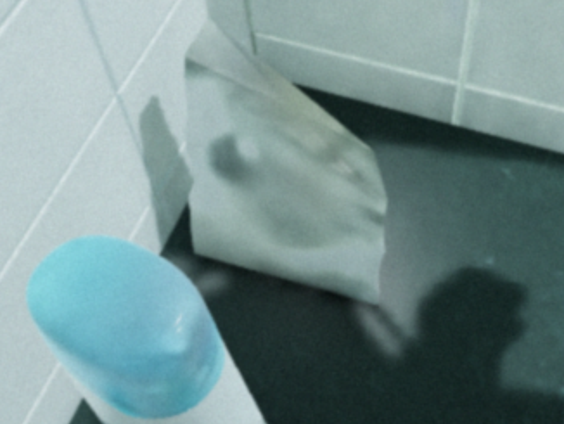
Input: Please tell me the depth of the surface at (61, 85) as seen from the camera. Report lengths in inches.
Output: 11.7 inches.
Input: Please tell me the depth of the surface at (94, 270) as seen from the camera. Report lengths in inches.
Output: 6.7 inches.
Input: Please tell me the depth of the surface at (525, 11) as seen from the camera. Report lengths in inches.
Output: 14.4 inches.
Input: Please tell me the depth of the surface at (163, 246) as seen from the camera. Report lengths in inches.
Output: 16.8 inches.
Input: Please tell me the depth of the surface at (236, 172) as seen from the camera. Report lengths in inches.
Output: 14.1 inches.
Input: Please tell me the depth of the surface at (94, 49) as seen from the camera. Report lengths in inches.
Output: 12.2 inches.
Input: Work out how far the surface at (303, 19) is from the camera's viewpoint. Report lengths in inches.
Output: 16.8 inches.
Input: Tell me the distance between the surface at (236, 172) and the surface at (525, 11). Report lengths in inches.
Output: 5.8 inches.
